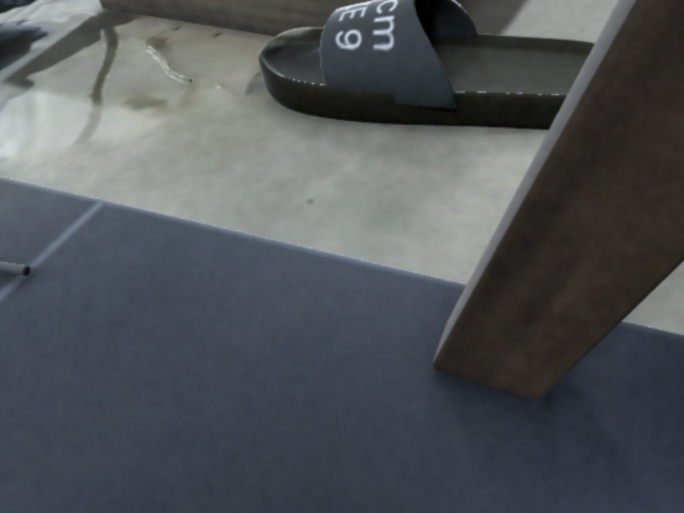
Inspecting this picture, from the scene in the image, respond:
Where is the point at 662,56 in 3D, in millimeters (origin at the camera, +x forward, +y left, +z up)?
(116, -66, 41)

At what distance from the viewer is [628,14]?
0.375 ft

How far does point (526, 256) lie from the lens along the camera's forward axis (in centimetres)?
17.3

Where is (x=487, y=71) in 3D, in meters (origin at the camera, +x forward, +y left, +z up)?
(0.401, -0.103, 0.131)

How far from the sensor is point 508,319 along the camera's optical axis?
198 millimetres

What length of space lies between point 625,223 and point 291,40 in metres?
0.37

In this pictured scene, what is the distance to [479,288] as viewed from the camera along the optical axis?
0.632 ft

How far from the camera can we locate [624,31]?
0.380ft

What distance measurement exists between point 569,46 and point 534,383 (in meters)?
0.29

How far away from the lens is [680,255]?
0.15 m

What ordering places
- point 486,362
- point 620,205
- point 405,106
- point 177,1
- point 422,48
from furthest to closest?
point 177,1
point 405,106
point 422,48
point 486,362
point 620,205

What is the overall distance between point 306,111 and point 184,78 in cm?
12.4

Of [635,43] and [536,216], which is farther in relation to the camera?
[536,216]

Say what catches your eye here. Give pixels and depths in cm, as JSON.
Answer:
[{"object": "black slipper", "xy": [406, 66], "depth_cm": 36.6}]

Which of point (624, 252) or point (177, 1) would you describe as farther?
point (177, 1)

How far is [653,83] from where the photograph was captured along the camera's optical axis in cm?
12.0

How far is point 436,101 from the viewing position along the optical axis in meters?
0.37
